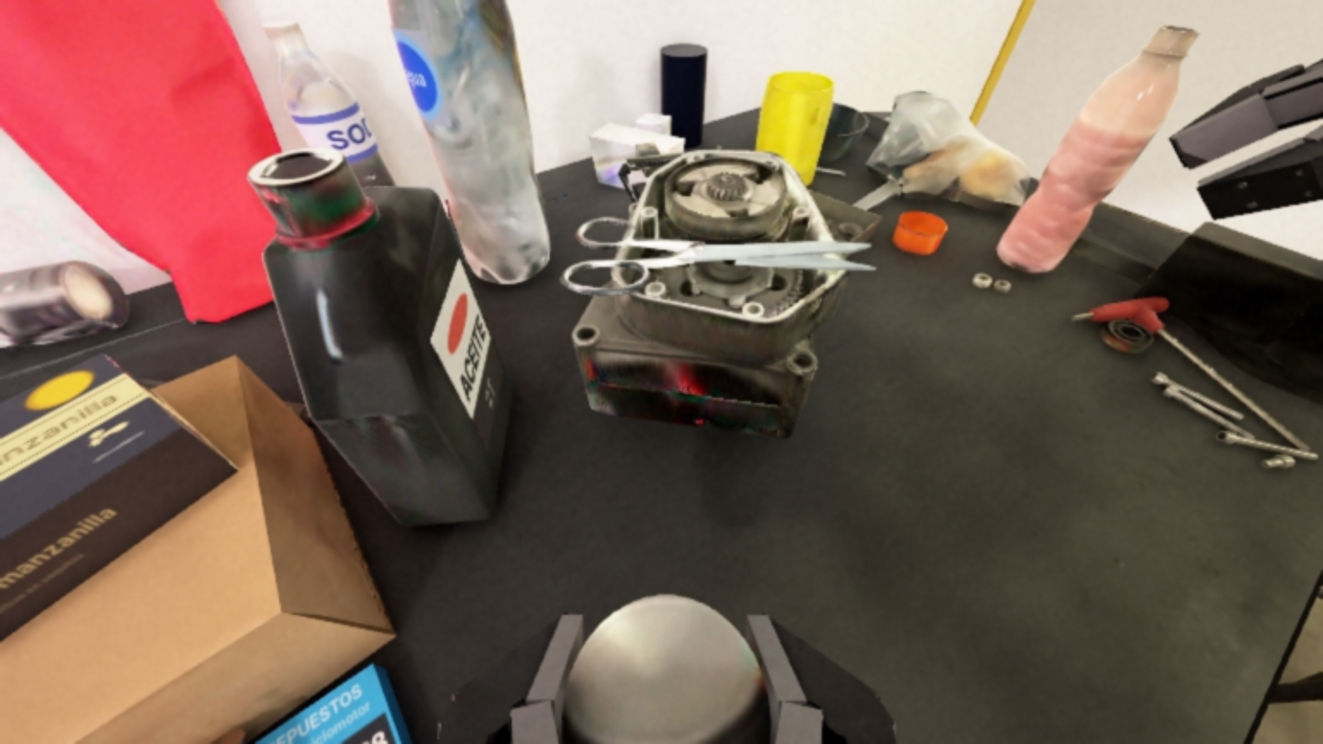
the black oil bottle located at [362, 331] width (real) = 4.3 in
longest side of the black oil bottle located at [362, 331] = 8.5 in
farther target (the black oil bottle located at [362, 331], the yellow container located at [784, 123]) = the yellow container
